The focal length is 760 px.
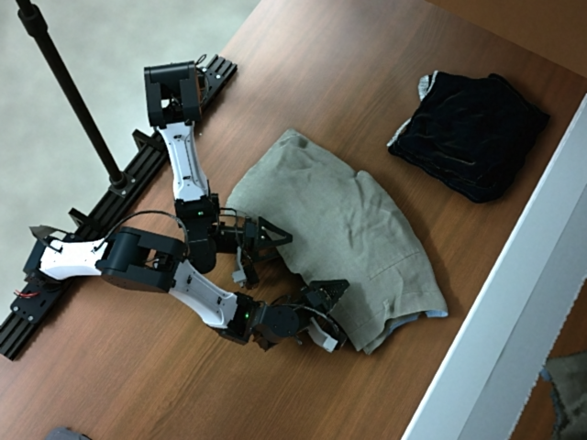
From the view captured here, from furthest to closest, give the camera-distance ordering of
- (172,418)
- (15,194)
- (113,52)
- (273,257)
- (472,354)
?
(113,52) > (15,194) > (273,257) > (172,418) > (472,354)

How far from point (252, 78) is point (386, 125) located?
0.34 metres

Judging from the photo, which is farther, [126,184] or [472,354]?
[126,184]

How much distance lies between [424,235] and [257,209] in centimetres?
35.9

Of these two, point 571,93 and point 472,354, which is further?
point 571,93

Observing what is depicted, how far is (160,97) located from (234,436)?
65.2 centimetres

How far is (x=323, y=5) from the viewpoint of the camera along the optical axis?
1.88m

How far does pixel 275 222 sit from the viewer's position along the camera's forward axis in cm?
157.4

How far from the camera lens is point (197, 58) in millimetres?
2726

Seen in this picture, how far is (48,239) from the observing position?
1.43 m

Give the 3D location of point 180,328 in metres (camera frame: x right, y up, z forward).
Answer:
(-0.230, -0.221, 1.542)

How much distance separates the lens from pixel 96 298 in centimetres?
157.4

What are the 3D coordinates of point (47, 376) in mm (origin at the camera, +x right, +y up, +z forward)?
(-490, -311, 1507)

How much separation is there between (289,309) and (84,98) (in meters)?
1.60

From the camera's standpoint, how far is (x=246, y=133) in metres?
1.73

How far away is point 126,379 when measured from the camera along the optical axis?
150.1 cm

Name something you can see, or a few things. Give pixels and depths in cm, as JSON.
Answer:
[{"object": "black folded clothes", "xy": [447, 137], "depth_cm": 162.7}]

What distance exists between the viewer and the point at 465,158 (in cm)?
161.6
